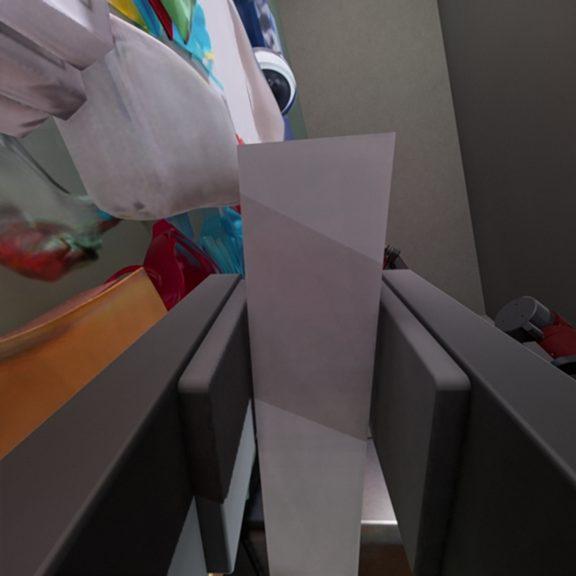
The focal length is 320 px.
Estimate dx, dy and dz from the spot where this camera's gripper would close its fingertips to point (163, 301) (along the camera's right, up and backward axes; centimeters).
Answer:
(-9.3, 0.1, -15.8)

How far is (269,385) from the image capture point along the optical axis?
52 mm

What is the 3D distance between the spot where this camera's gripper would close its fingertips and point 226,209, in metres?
0.354

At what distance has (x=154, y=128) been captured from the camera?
7.73 inches

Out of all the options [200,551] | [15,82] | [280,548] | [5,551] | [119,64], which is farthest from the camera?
[119,64]

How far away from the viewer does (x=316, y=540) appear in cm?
6.5

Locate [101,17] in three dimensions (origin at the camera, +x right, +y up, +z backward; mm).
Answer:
(-73, 107, -125)

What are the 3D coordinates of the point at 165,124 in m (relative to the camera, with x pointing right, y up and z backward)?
(-0.079, 0.106, -0.205)

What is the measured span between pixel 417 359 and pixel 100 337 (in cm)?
15.8

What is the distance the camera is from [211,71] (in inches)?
18.92

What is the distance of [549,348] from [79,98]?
2.489 feet

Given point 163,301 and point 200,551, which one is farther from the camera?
point 163,301

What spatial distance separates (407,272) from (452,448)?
36 mm

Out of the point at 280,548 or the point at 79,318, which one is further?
the point at 79,318

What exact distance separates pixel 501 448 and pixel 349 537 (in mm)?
56

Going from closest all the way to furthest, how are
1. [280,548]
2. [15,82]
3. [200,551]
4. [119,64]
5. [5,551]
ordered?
1. [5,551]
2. [200,551]
3. [280,548]
4. [15,82]
5. [119,64]

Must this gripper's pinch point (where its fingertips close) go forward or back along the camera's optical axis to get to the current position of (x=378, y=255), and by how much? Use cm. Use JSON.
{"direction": "back", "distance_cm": 2.4}

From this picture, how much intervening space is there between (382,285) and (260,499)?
1.507 feet

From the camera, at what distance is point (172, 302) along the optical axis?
22.9cm

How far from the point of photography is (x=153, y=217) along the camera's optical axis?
216mm

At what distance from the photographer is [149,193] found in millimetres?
199

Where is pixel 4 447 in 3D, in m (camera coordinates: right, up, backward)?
(-0.101, -0.057, -0.113)

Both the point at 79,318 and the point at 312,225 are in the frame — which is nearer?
the point at 312,225

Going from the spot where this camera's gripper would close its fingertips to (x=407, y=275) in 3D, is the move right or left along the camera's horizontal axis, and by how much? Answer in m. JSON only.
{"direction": "right", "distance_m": 0.018}

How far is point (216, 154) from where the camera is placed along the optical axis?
0.884ft

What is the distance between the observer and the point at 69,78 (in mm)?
147

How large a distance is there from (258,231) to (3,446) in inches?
5.34
